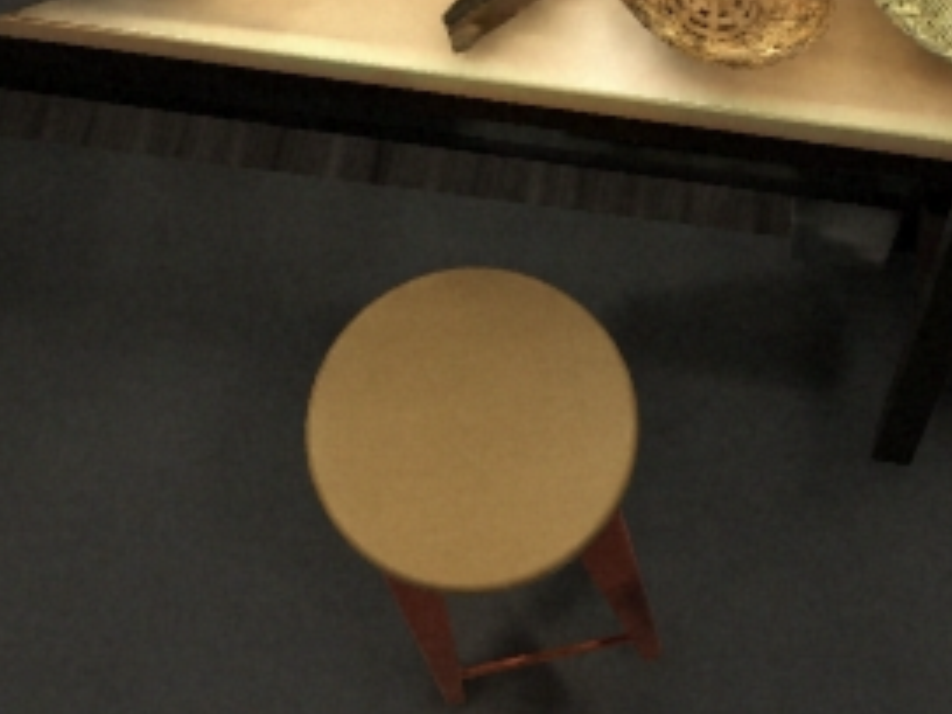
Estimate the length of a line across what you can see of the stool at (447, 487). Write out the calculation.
Physical size ~ 30.9 cm
Opposite edges: (327, 514), (636, 445)
Apparent size = sqrt((636 - 327)**2 + (514 - 445)**2) = 317 px
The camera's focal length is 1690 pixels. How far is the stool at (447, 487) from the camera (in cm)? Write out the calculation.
Distance = focal length * physical size / apparent size = 1690 * 30.9 / 317 = 164.7 cm
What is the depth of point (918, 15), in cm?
146.8
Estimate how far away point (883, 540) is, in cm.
224.4
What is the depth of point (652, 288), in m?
2.453
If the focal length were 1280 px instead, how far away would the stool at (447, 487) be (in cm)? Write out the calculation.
Distance = focal length * physical size / apparent size = 1280 * 30.9 / 317 = 124.8 cm
